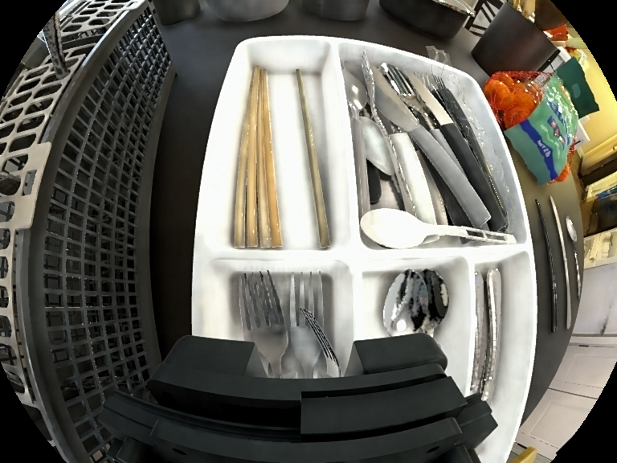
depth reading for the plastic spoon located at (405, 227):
157mm
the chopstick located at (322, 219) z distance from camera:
171mm
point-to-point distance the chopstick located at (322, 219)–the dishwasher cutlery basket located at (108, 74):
199mm
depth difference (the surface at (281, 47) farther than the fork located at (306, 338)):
30mm
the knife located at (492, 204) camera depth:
163mm
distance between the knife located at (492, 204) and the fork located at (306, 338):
199mm
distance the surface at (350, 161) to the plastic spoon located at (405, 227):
62mm
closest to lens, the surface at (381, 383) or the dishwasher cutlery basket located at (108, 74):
the surface at (381, 383)
